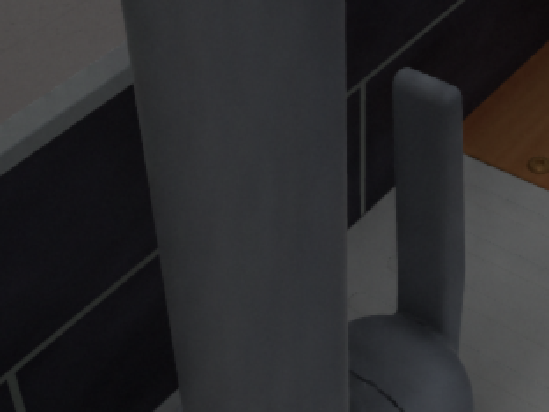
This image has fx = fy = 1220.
How long would a straight line from the spot at pixel (18,381) to the tap spout seen at (254,99) be (millimetres)? Reply in plain English.
=> About 134 mm.
The spot at pixel (20,2) — depth (millimetres)? Reply in plain English.
=> It's 1439 mm away.
Is the tap spout seen at (254,99) at less than 70 mm from the camera? (yes/no)
=> No
